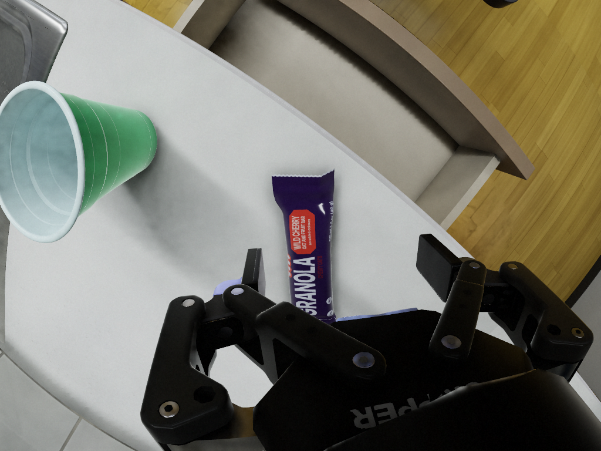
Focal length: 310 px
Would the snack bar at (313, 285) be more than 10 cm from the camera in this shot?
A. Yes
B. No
A
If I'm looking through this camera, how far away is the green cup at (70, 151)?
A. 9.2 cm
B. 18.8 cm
B
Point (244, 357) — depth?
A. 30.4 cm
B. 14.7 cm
A
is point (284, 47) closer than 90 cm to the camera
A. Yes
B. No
A
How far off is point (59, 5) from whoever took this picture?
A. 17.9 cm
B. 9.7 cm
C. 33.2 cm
A
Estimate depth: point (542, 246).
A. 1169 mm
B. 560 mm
A
